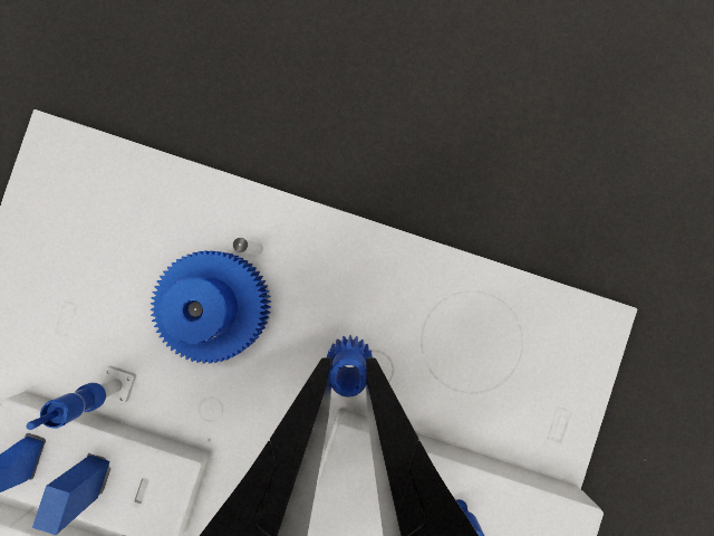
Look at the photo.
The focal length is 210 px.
Compute the depth of the point at [201, 79] in camera coordinates.
Options: 5.3 in | 10.1 in
Answer: 5.3 in
Tell me the distance from the viewpoint to the large blue round gear near [191, 336].
Options: 0.5 in | 1.0 in | 2.0 in | 4.1 in
Answer: 4.1 in
Please verify whether the lens is less than 8.9 in from the point at [416, 136].
Options: No | Yes
Answer: Yes
Calculate the distance from the small blue block near [21, 461] to the large blue round gear near [191, 336].
Options: 3.1 in | 8.9 in | 6.3 in | 4.5 in
Answer: 4.5 in
Estimate the camera's range to the small blue block near [21, 461].
Options: 7.7 in | 24.7 in | 4.3 in | 13.8 in
Answer: 4.3 in
Depth estimate for the point at [167, 132], please.
Options: 5.2 in | 2.5 in | 10.9 in
Answer: 5.2 in
